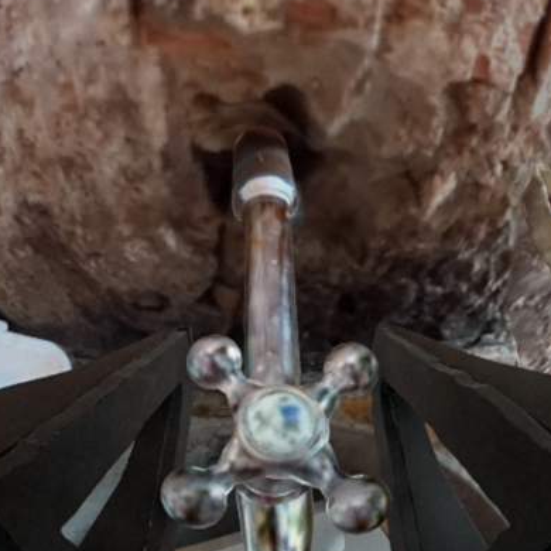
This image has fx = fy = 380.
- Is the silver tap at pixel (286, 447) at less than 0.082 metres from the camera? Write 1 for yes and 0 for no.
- 1
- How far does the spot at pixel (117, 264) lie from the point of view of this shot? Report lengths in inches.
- Estimated at 9.7 inches.
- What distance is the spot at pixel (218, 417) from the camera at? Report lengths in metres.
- 0.320 metres from the camera.
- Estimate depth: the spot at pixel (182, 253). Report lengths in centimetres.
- Around 24.4 centimetres.
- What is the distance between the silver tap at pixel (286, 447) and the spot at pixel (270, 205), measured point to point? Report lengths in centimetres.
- Looks like 12.1 centimetres.
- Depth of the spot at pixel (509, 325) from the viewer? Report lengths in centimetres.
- Roughly 35.0 centimetres.
